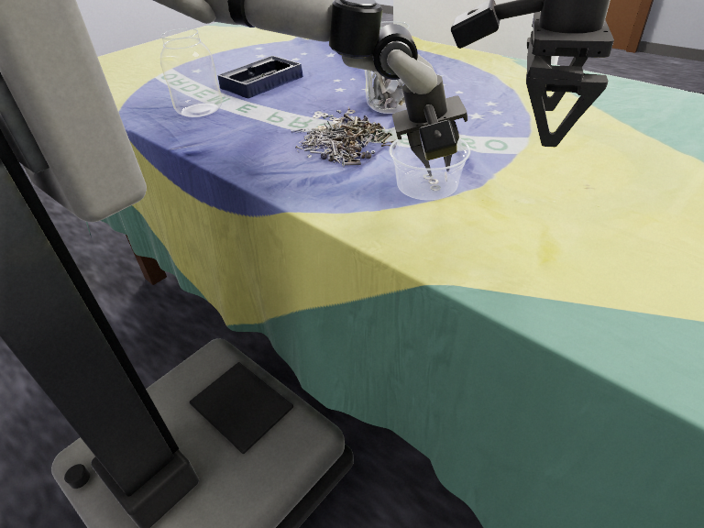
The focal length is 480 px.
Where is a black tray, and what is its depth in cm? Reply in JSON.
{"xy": [250, 74], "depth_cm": 118.5}
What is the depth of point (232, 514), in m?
0.92
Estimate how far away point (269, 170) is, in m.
0.84
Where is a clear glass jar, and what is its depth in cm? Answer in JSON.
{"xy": [185, 57], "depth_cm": 94.8}
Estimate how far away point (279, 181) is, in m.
0.81
